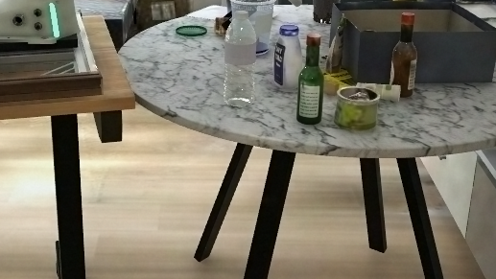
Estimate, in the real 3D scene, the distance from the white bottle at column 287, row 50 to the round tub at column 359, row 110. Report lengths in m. They're about 0.25 m apart.
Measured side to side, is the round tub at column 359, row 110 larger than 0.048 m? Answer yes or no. yes
